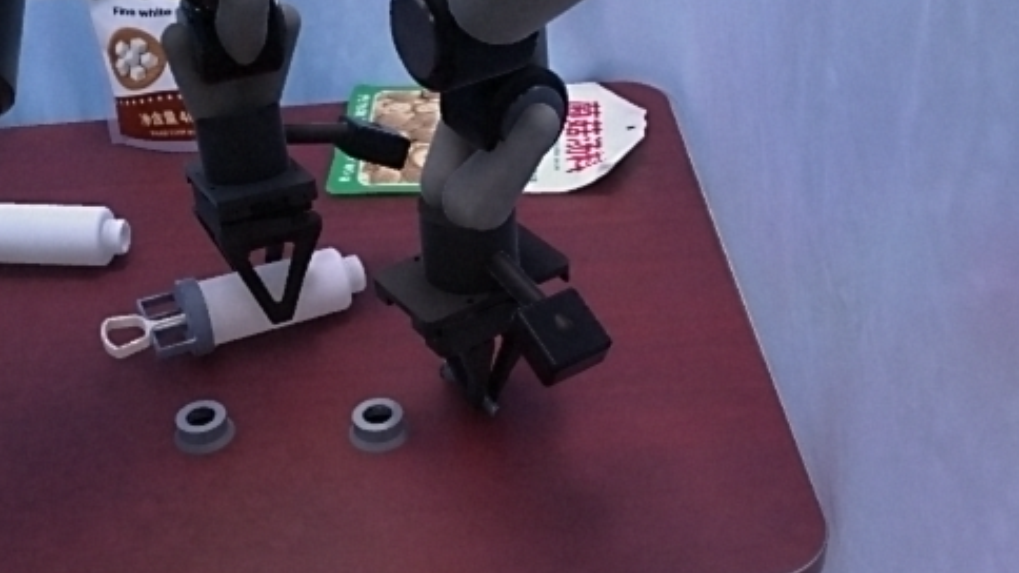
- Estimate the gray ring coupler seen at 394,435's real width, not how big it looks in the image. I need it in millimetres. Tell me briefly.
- That'd be about 37 mm.
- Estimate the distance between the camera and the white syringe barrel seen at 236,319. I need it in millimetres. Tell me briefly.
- Its depth is about 903 mm.
